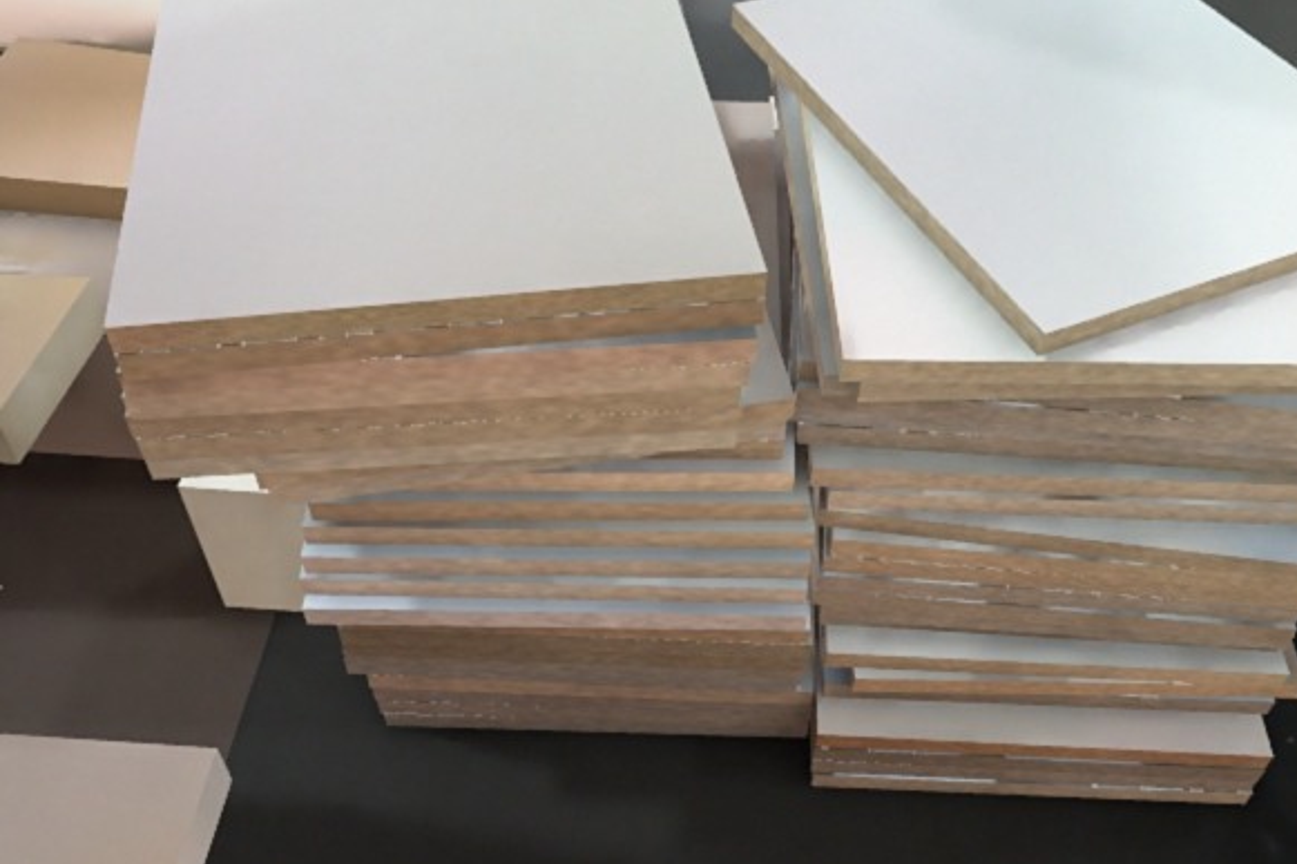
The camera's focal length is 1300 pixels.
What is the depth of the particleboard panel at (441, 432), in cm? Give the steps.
Actual span ≈ 23.6 cm
Edges: (141, 451), (740, 415)
Span in the image = √((740 - 141)² + (451 - 415)²) = 600 px
Depth = focal length · actual span / span in the image = 1300 · 23.6 / 600 = 51.1 cm
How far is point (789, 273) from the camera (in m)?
0.683
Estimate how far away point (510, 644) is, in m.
0.651
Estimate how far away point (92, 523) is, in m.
0.803
